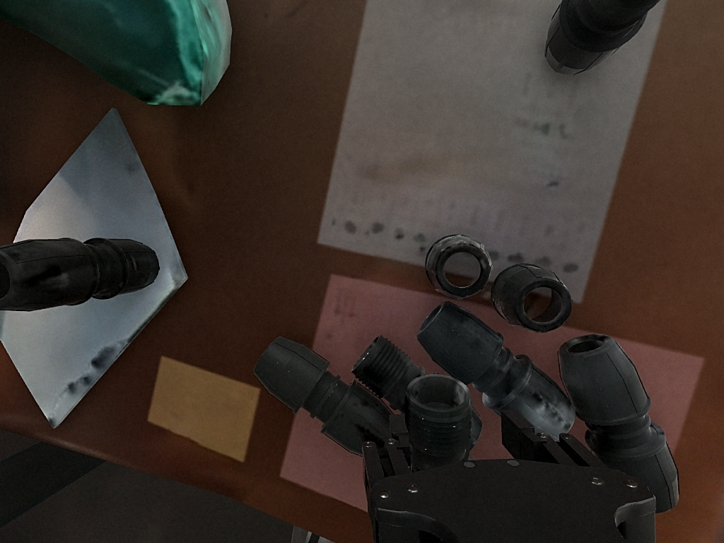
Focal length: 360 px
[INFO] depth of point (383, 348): 256mm
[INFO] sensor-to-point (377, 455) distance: 147mm
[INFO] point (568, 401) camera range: 241mm
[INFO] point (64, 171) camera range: 313mm
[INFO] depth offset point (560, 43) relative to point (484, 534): 123mm
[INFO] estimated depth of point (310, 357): 272mm
